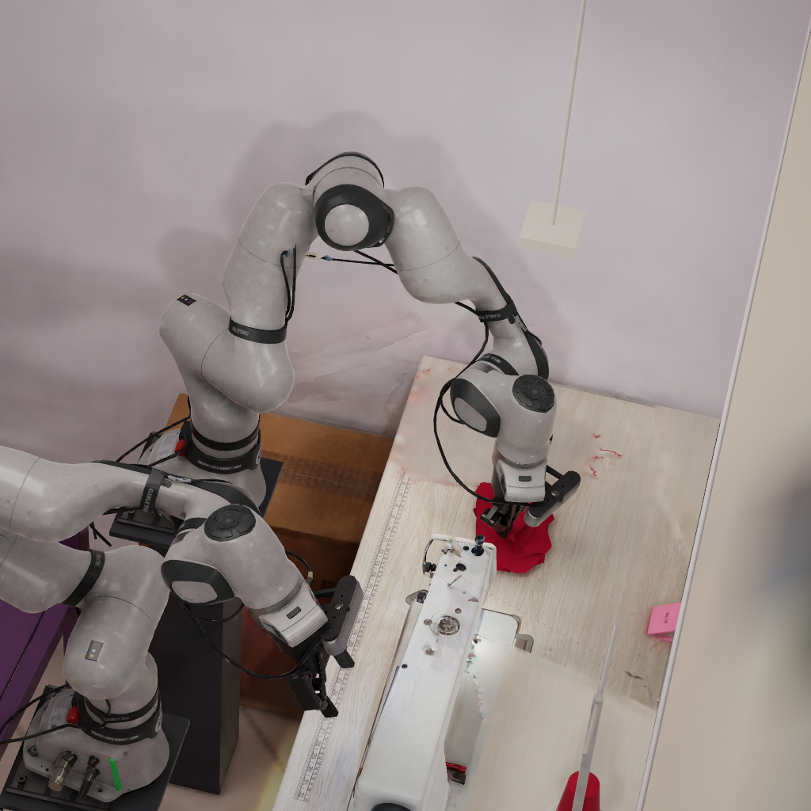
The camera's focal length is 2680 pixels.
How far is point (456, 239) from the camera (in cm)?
417.9
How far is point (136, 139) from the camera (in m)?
4.593
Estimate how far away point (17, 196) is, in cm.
476.2
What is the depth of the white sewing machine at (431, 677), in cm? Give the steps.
Actual span ~ 17.8 cm
Edge pixels: (391, 665), (496, 697)
Apparent span = sqrt((496 - 391)**2 + (697 - 665)**2) = 110 px
Distance = focal length * actual span / apparent span = 2680 * 17.8 / 110 = 433.7 cm
